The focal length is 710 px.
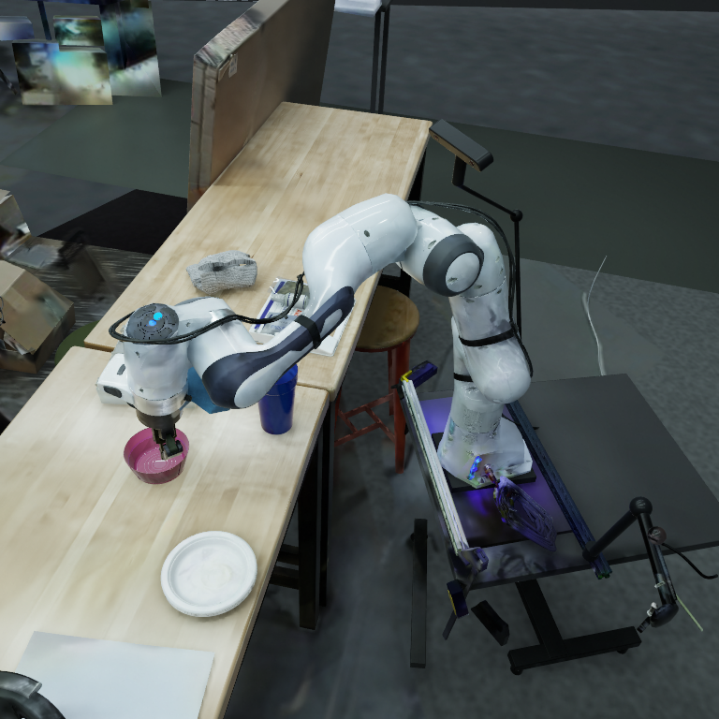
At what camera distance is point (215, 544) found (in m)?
1.207

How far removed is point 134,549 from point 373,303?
50.48 inches

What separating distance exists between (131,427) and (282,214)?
0.900 metres

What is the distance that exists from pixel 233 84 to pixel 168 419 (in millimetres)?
1384

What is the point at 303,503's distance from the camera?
1701 millimetres

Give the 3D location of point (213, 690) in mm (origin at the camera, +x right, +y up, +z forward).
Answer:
(-213, -484, 1034)

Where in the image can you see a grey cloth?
[210,271]

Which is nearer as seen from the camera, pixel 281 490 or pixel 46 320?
pixel 281 490

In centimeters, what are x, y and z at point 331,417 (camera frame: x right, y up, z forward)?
(-6.4, -13.3, 163.4)

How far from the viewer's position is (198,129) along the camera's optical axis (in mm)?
2102

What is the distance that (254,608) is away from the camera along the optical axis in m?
1.138

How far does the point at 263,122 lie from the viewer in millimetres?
2575

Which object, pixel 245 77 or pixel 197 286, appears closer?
pixel 197 286

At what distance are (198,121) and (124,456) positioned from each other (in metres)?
1.181

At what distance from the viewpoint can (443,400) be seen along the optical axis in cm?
182.6

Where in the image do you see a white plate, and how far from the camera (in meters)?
[201, 571], 1.168 meters

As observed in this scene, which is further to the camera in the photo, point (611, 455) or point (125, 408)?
point (611, 455)

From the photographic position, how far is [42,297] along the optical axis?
293.8 cm

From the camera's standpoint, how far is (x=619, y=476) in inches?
66.27
